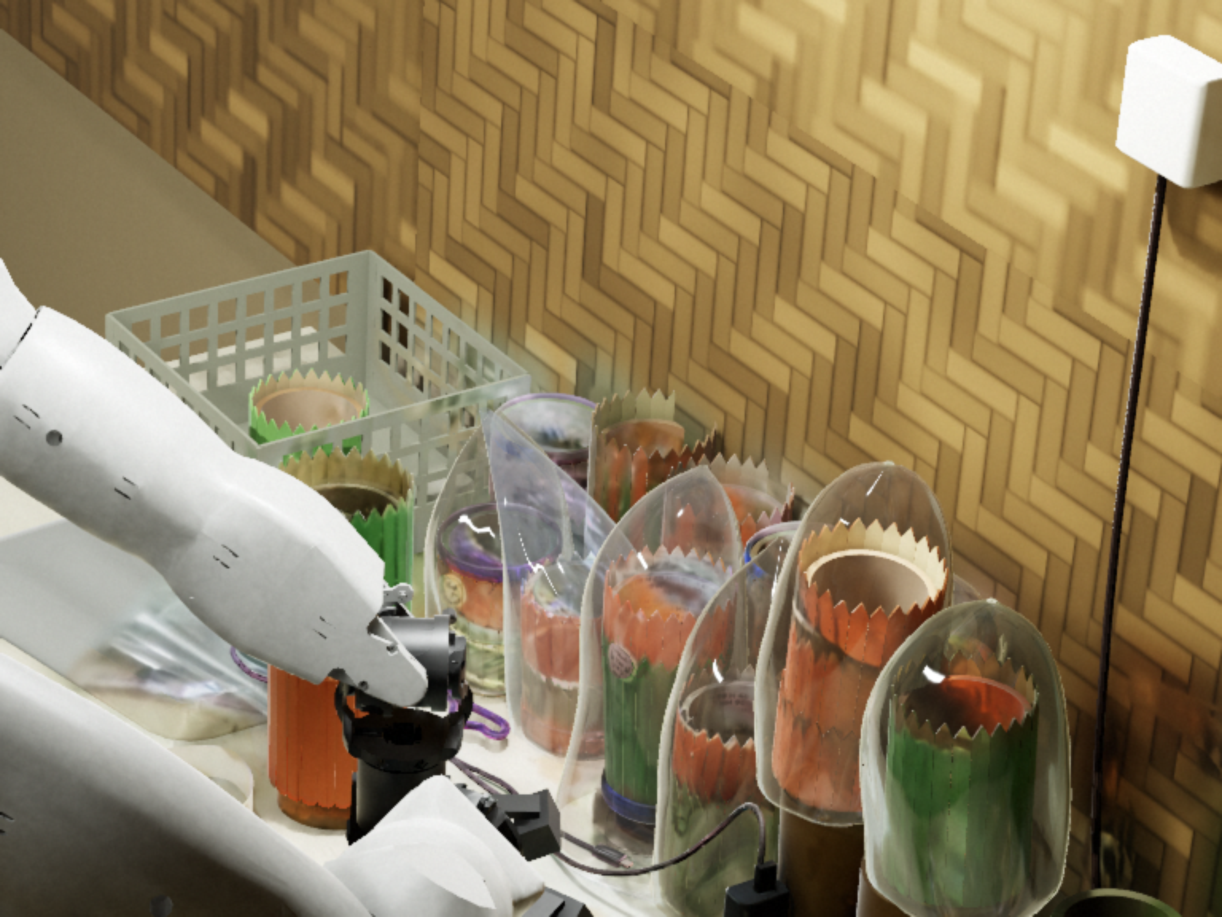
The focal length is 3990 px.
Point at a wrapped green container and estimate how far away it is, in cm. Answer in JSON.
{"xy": [990, 825], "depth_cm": 243.3}
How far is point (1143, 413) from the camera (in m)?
2.501
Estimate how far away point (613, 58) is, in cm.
292.2
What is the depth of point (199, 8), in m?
3.483
